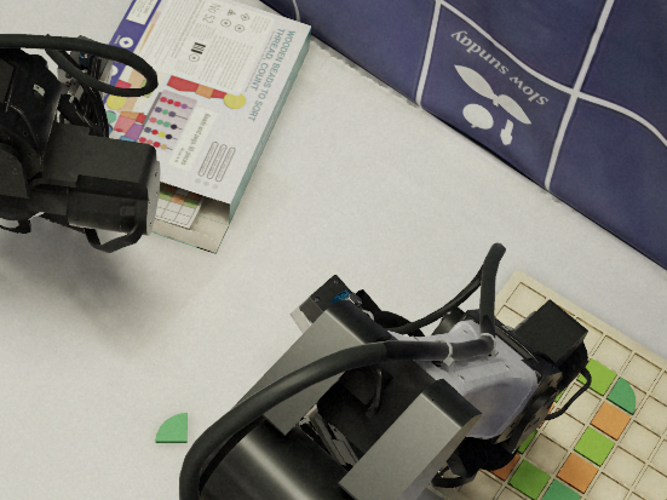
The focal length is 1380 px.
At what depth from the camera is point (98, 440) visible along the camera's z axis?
1.101 m

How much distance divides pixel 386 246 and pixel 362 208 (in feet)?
0.146

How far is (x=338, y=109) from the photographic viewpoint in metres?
1.304

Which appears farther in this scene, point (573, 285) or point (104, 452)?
point (573, 285)

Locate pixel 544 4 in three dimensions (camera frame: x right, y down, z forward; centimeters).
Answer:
(17.2, -20.1, 112.2)

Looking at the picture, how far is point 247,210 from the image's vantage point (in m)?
1.233

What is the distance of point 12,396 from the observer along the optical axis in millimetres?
1114

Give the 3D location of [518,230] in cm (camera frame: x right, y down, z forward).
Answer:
(16.9, -1.8, 124.9)

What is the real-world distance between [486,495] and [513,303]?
0.606 feet

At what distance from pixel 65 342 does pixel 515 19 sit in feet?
1.504

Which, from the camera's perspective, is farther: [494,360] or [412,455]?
[494,360]

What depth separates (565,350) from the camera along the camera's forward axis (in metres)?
0.949

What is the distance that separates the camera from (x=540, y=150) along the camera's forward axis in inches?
48.58

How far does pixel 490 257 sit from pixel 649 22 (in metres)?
0.295

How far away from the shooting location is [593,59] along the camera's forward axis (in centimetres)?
113.9

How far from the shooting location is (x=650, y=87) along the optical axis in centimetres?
112.9

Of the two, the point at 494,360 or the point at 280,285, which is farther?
the point at 280,285
